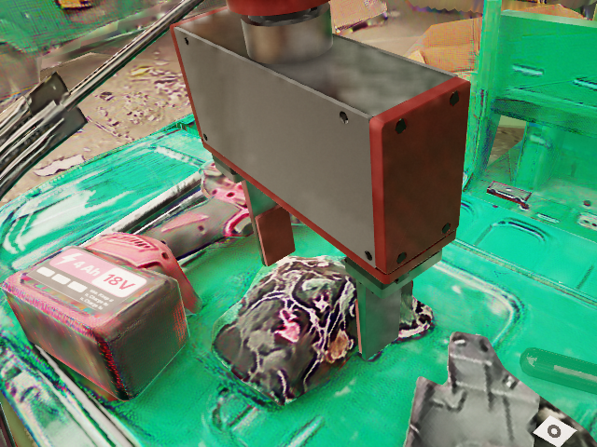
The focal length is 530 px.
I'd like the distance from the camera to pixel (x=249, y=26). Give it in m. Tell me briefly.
Roughly 0.212 m from the viewpoint.
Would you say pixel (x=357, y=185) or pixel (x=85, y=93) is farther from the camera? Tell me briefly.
Pixel (x=85, y=93), I'd say.
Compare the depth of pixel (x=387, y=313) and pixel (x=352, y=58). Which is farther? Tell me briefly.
Looks like pixel (x=387, y=313).
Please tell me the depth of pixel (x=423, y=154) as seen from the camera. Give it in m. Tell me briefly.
About 0.187 m from the camera.
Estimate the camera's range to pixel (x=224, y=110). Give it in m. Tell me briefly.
0.266 m, roughly.
